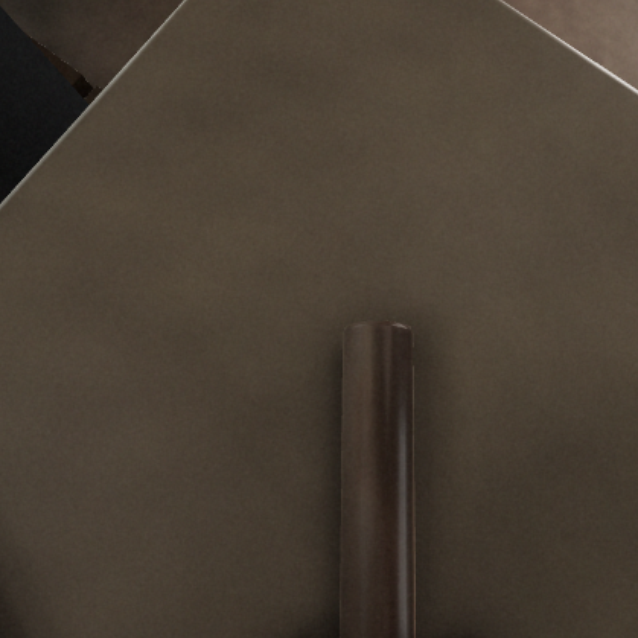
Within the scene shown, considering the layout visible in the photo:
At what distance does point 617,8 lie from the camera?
2.944 ft

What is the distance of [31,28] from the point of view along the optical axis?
110.1 centimetres

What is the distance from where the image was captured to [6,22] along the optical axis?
25.2cm

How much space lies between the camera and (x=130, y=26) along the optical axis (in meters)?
1.07

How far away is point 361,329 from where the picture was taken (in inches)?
2.41

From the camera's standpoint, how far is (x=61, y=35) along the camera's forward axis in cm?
108.4

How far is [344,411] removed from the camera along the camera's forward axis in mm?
61

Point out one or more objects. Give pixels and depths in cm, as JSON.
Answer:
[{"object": "metal shaft", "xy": [387, 625], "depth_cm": 4.8}]

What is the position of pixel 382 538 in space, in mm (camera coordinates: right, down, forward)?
(11, 34, 51)

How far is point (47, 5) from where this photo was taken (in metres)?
1.11

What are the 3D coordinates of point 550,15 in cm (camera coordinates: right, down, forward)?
(56.3, -65.8, 91.7)
